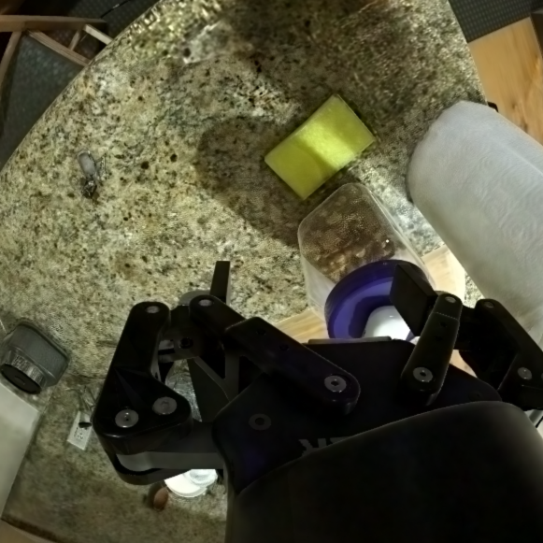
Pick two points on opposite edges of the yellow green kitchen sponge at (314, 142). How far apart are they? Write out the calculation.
Real size ~ 7.0 cm
Opposite edges: (299, 126), (339, 170)
Apparent size = sqrt((339 - 299)**2 + (170 - 126)**2) = 59 px
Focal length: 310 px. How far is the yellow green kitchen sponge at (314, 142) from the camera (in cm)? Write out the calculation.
Distance = focal length * real size / apparent size = 310 * 7.0 / 59 = 36.8 cm
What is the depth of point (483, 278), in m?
0.201
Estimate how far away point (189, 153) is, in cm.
37.9
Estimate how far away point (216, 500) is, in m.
1.010
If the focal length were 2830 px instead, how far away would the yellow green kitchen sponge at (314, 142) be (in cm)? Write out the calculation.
Distance = focal length * real size / apparent size = 2830 * 7.0 / 59 = 335.8 cm
